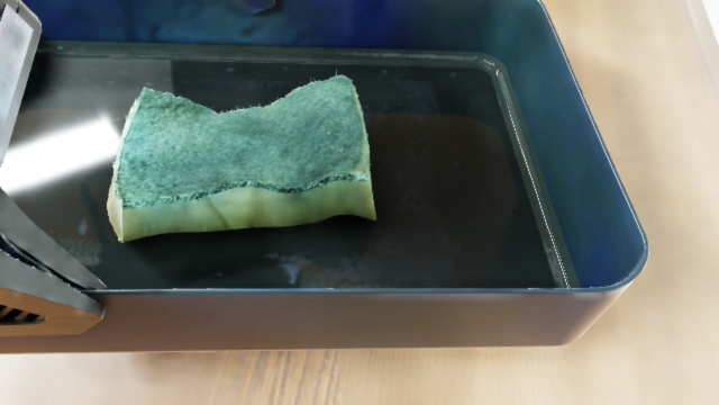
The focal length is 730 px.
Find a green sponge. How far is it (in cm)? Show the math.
Location: (316, 173)
Endpoints: (113, 165), (368, 144)
Size in the image = √((368 - 113)² + (165 - 144)²) = 256 px
Real size ≈ 9.6 cm
Distance from the camera = focal length × real size / size in the image = 730 × 9.6 / 256 = 27.4 cm
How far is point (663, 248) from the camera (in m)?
0.344
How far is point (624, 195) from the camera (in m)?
0.251
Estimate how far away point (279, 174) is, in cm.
27.4
